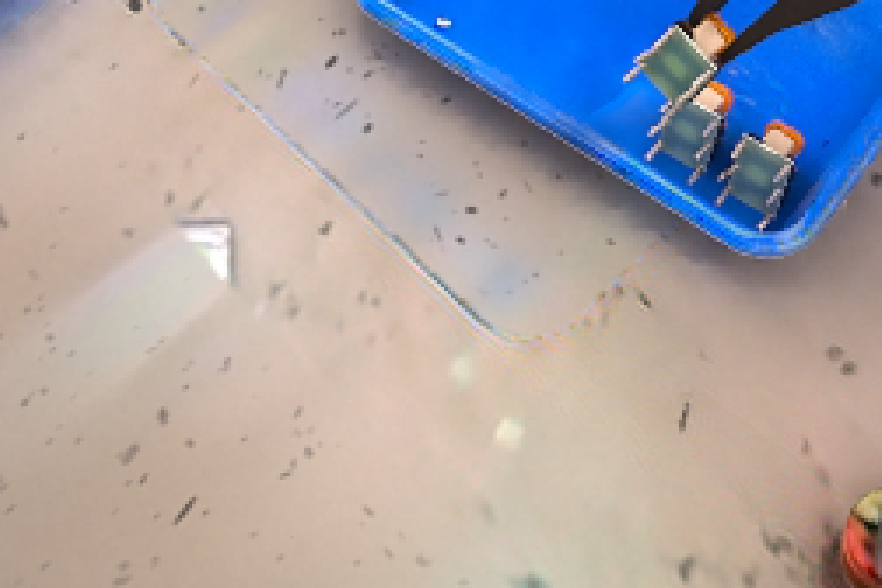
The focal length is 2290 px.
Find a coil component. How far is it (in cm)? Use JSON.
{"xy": [673, 54], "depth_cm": 91.5}
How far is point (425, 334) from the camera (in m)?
0.989
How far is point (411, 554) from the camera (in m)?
0.939
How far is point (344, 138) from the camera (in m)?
1.039
